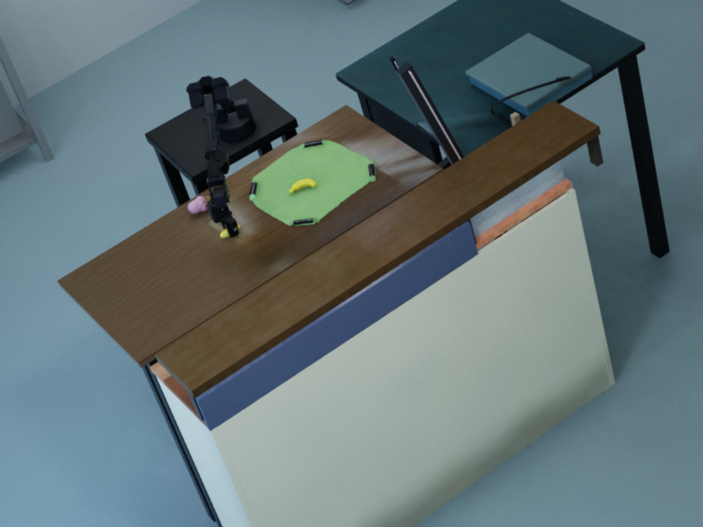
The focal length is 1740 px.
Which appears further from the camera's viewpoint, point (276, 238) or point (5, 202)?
point (5, 202)

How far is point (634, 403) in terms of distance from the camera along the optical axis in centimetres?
471.4

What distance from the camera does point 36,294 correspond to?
226.00 inches

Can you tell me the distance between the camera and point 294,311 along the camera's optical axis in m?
4.074

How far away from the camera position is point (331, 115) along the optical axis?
4790 millimetres

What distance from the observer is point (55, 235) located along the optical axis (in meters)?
5.969

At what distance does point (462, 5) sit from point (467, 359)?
3.891 feet

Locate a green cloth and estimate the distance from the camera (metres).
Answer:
[343,167], 4.589 metres

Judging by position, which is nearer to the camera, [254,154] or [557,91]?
[557,91]

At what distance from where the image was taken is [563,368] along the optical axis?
463.7 cm

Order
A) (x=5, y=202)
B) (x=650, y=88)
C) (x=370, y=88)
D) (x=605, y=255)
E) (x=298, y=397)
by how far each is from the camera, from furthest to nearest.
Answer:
(x=5, y=202) → (x=650, y=88) → (x=605, y=255) → (x=370, y=88) → (x=298, y=397)

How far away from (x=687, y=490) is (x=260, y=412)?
3.778 ft

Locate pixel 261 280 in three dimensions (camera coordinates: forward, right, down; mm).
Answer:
(4317, -222, 43)

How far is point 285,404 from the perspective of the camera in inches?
162.11

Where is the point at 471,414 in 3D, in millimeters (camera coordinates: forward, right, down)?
(4508, 310, 390)

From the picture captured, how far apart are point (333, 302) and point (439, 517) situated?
810 mm

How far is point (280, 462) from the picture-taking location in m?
4.193

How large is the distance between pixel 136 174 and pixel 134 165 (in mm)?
60
